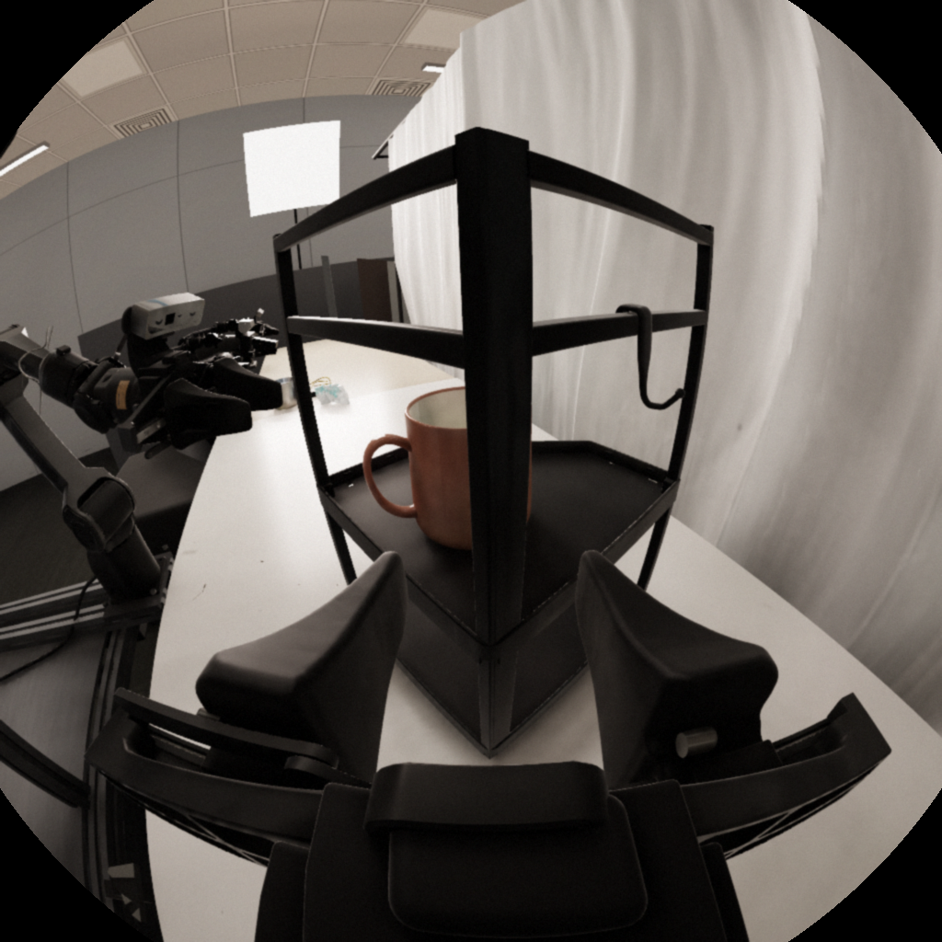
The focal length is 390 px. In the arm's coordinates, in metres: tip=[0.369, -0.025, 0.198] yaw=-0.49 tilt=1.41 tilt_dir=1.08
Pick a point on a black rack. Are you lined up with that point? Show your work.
Black rack: pixel (522, 644)
Spot straight below the gripper: (491, 784)
Gap right in the image ~ 0.017 m
Gap up in the image ~ 0.038 m
Image right, in the arm's axes = (cos(yaw), sin(yaw)) = (cos(-0.49), sin(-0.49)) = (0.882, -0.471)
Image up, in the arm's axes = (-sin(yaw), cos(yaw)) = (0.471, 0.882)
Move = gap right * image right + gap up * image up = 0.017 * (0.882, -0.471) + 0.038 * (0.471, 0.882) = (0.033, 0.026) m
New position = tip + move = (0.369, -0.025) + (0.033, 0.026) = (0.402, 0.001) m
Distance to move = sqrt(0.033**2 + 0.026**2) = 0.042 m
Lined up (within 0.02 m)? 0.042 >= 0.02, so no
